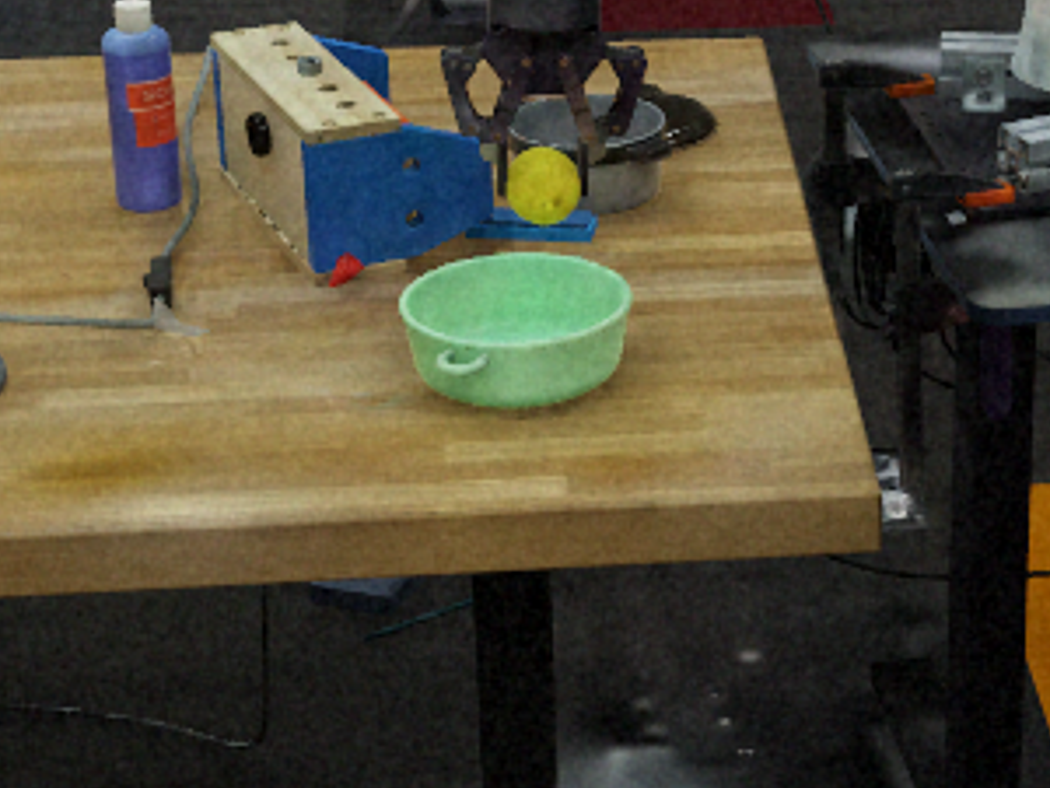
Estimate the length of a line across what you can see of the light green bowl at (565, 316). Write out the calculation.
True size ≈ 14.4 cm
Opposite edges: (406, 330), (626, 330)
Size in the image = 626 − 406 = 220 px
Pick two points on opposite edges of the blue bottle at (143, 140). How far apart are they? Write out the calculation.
True size ≈ 14.1 cm
Opposite edges: (134, 35), (150, 213)
Size in the image = √((150 − 134)² + (213 − 35)²) = 179 px
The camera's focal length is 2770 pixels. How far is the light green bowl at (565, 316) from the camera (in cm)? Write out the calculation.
Distance from the camera = focal length × true size / size in the image = 2770 × 14.4 / 220 = 181.3 cm
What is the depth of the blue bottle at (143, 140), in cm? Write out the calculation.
Distance from the camera = focal length × true size / size in the image = 2770 × 14.1 / 179 = 218.2 cm
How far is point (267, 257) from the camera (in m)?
2.061
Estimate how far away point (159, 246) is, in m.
2.077
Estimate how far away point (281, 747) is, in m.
2.820
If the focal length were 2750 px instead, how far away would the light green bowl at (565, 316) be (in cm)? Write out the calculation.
Distance from the camera = focal length × true size / size in the image = 2750 × 14.4 / 220 = 180.0 cm
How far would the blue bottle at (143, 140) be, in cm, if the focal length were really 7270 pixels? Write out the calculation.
Distance from the camera = focal length × true size / size in the image = 7270 × 14.1 / 179 = 572.7 cm
